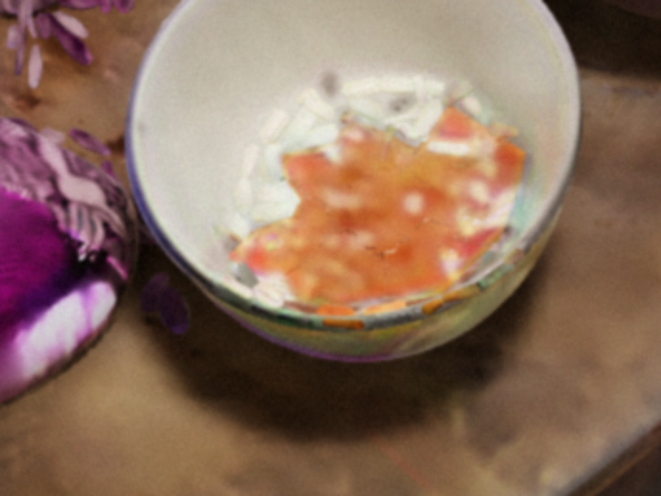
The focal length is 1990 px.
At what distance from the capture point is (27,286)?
1.629 feet

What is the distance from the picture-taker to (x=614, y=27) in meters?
0.55

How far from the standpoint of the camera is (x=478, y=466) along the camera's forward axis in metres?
0.50

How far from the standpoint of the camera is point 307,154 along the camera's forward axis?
52.8 centimetres

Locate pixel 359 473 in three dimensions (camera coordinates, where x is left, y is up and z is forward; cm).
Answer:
(-0.7, -5.7, 50.2)

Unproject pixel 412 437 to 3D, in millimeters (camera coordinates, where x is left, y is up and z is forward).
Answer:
(-21, -48, 504)

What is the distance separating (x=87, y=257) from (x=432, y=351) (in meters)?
0.09

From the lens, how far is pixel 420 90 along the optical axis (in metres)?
0.53

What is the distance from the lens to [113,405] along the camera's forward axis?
0.52 meters

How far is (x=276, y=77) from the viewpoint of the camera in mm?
533

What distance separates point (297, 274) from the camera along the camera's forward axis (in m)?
0.51

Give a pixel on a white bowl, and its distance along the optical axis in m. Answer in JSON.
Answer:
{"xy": [305, 41], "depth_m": 0.530}
